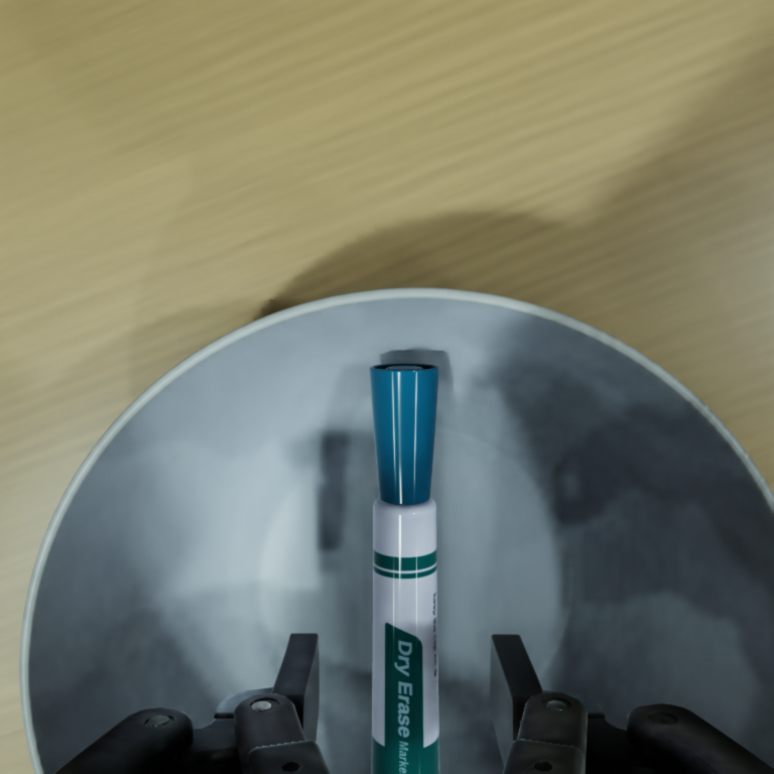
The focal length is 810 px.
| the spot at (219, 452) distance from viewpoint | 8.6 inches |
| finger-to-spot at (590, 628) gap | 2.4 inches |
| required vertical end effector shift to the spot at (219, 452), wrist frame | 2.1 inches up |
